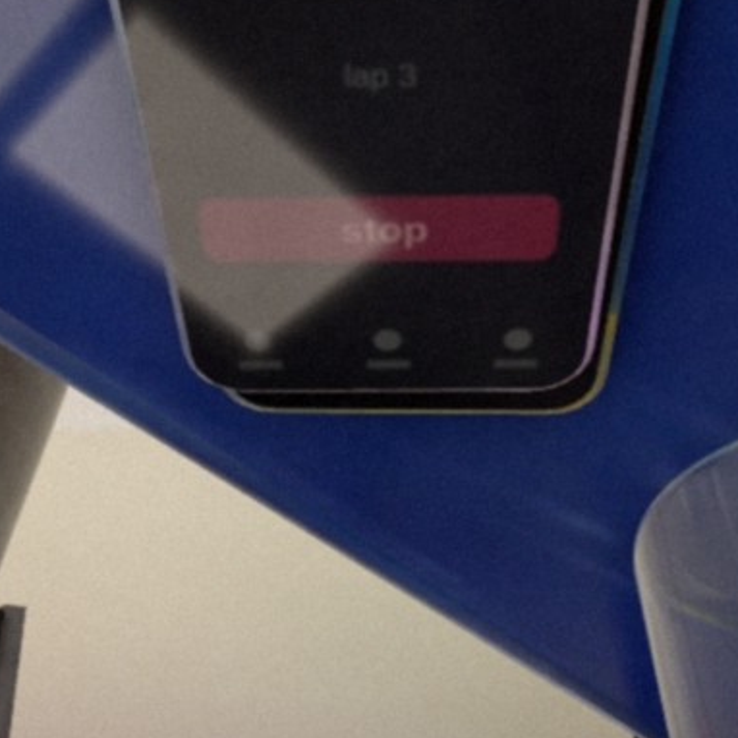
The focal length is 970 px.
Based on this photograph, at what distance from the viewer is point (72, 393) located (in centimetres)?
88.0

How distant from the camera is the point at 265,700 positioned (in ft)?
5.793

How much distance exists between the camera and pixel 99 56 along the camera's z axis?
16.4cm

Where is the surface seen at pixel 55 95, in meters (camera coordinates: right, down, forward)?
(-0.055, -0.048, 0.169)

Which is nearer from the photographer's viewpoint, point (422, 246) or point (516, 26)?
point (516, 26)

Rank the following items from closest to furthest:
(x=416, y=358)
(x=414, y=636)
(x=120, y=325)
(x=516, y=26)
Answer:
(x=516, y=26), (x=416, y=358), (x=120, y=325), (x=414, y=636)

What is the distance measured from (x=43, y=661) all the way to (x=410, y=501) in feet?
5.347

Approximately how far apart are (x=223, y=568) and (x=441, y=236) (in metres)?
1.400

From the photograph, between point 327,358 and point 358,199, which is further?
point 327,358

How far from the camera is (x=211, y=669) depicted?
1.699 metres

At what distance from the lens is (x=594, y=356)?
7.59 inches

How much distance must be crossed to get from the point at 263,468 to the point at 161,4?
0.122 metres

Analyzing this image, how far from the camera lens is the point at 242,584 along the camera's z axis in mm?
1529

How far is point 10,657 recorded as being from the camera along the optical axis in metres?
0.203

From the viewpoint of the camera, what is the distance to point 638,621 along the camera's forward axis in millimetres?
273

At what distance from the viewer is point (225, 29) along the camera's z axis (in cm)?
14.0

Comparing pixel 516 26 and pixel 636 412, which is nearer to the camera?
pixel 516 26

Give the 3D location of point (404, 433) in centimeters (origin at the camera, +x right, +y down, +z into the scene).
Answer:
(0.8, 1.5, 22.4)

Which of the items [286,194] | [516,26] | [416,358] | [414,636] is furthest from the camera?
[414,636]

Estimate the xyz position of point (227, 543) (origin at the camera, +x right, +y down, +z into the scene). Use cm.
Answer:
(-21.1, 26.0, 146.1)

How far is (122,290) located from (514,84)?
94mm

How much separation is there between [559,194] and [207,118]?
57mm

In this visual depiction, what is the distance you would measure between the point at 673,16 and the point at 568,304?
5.1 cm
